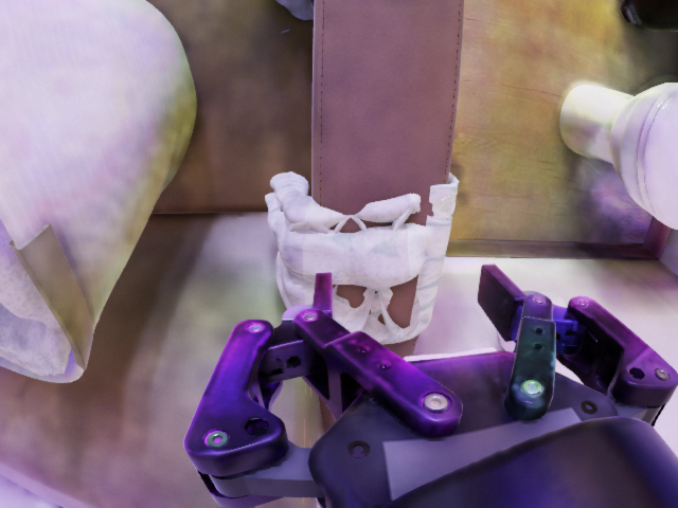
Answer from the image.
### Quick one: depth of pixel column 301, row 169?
Roughly 485 mm.

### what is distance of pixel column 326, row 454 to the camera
Roughly 66 mm.

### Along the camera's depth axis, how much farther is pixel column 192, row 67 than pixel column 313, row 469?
Roughly 324 mm.

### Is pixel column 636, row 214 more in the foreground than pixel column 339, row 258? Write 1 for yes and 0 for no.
0

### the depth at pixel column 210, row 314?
Roughly 367 mm.

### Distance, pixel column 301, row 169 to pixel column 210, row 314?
Roughly 242 mm.

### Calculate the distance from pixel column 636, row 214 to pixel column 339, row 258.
Roughly 1430 mm.

